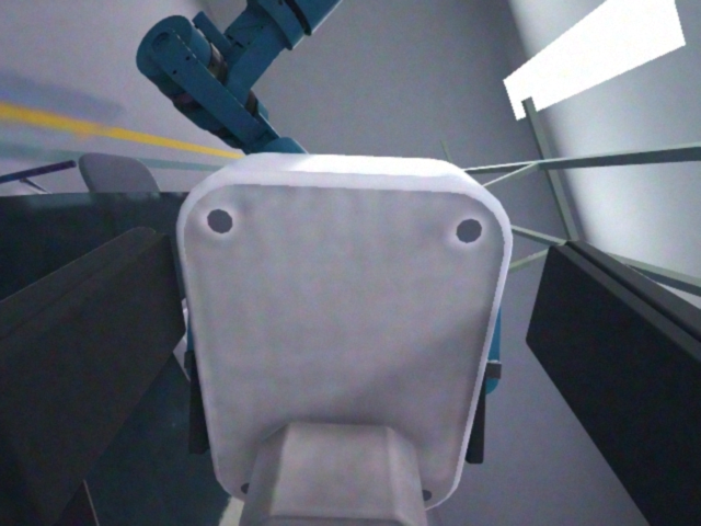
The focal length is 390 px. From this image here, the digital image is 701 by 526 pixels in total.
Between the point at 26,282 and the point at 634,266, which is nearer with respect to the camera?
the point at 26,282

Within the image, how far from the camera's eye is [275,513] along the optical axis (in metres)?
0.07

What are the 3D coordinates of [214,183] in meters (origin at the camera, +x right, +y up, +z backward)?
(-0.022, 0.013, -0.063)

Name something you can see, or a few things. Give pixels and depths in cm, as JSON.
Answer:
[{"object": "white adapter", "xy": [386, 251], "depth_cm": 6.7}]

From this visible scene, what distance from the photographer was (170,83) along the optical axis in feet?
1.33

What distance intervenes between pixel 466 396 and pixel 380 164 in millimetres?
50

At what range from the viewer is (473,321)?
7.3 cm

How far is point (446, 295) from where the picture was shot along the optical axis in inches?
2.79

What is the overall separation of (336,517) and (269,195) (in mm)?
56

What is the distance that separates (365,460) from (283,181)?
0.184 feet

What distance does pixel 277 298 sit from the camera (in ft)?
0.23

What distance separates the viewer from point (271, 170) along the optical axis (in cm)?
6.4

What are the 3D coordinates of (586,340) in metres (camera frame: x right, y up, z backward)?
(0.037, -0.012, -0.061)

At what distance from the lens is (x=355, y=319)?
0.07 metres

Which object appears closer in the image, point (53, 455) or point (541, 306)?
point (53, 455)

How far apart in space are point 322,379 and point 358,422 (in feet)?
0.05

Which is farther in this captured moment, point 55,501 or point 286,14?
point 286,14

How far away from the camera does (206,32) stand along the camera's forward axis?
41.7 cm
